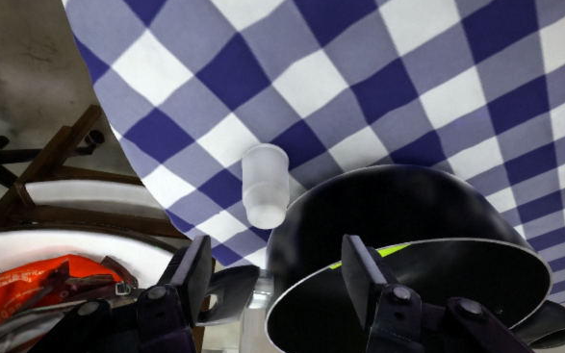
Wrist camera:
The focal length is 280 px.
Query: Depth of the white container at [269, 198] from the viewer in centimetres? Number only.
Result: 20.4
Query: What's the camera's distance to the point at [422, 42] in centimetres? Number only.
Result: 20.2
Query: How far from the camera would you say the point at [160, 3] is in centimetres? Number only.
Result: 17.5
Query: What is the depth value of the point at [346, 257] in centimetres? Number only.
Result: 12.3
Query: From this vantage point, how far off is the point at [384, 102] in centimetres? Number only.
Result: 23.1
